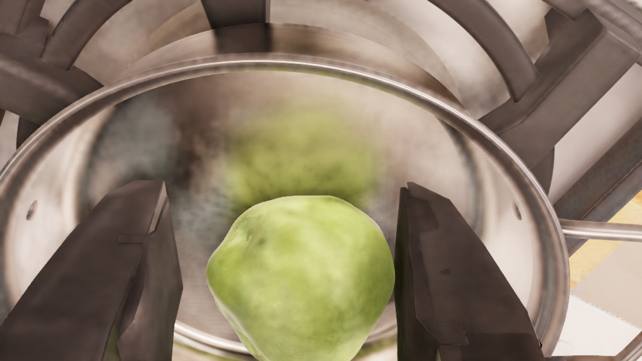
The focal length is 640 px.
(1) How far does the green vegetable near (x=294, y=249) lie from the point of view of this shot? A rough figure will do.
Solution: Approximately 4 in.
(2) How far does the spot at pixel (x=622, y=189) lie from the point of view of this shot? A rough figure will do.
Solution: Approximately 6 in.
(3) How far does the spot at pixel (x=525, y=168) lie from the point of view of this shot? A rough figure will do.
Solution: Approximately 4 in.
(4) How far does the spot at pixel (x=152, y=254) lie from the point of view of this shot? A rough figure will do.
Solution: Approximately 4 in.
